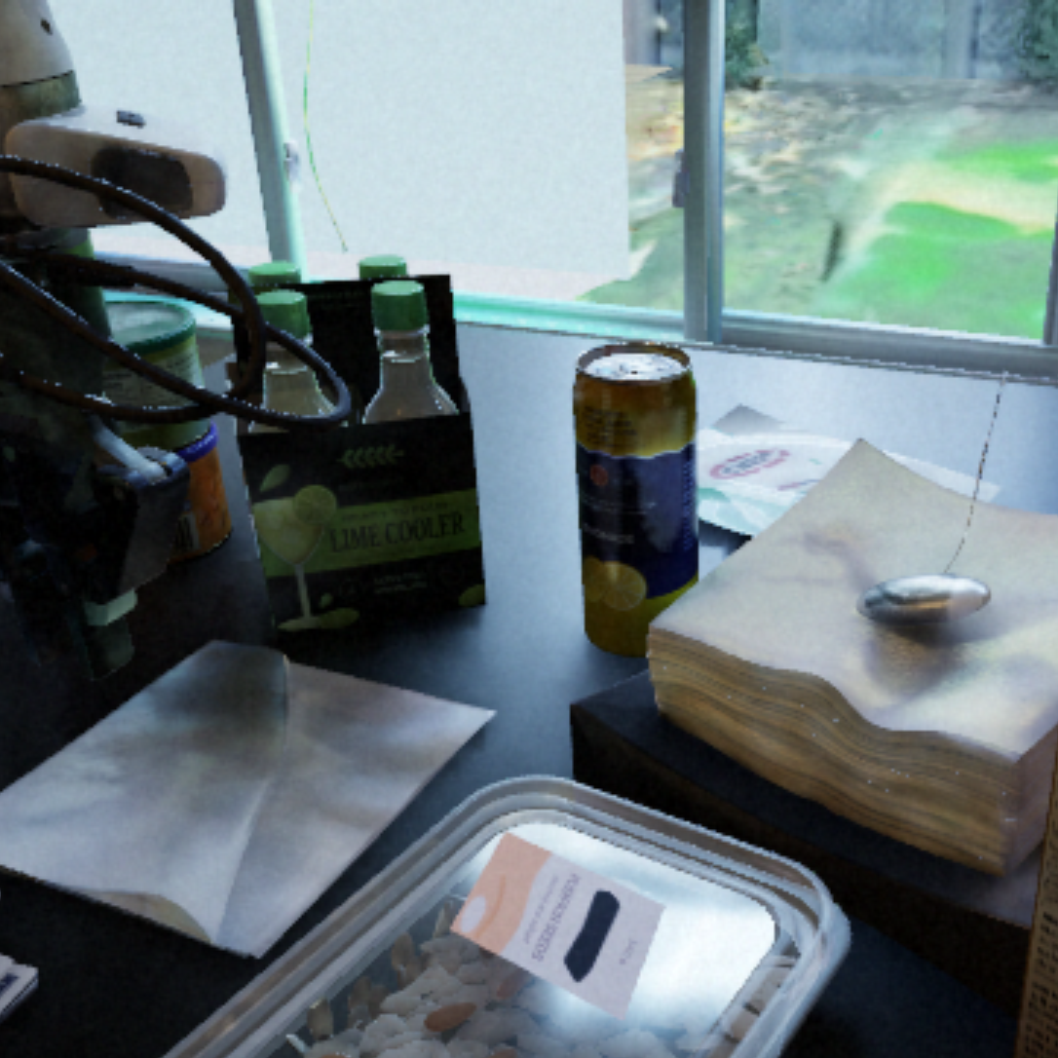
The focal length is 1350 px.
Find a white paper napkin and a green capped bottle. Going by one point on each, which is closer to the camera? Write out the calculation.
White paper napkin: pixel (229, 802), depth ≈ 54.7 cm
Green capped bottle: pixel (407, 363), depth ≈ 64.9 cm
Comparison: 54.7 < 64.9
Answer: white paper napkin
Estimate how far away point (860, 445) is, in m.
0.63
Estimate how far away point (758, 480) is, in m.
0.82
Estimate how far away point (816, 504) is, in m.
0.60
